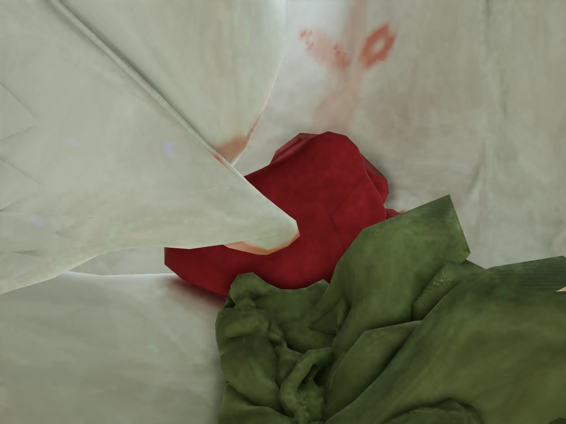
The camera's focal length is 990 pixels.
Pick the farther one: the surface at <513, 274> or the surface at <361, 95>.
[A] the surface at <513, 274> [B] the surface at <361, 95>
B
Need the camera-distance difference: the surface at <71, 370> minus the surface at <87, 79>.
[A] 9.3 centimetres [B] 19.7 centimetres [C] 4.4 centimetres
A
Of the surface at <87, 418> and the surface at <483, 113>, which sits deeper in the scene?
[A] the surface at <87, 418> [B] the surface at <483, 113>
B
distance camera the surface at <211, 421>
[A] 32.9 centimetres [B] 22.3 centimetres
B
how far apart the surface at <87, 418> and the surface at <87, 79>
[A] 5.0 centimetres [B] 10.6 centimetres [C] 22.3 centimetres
B
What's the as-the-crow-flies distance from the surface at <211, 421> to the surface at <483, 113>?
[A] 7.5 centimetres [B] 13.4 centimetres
B
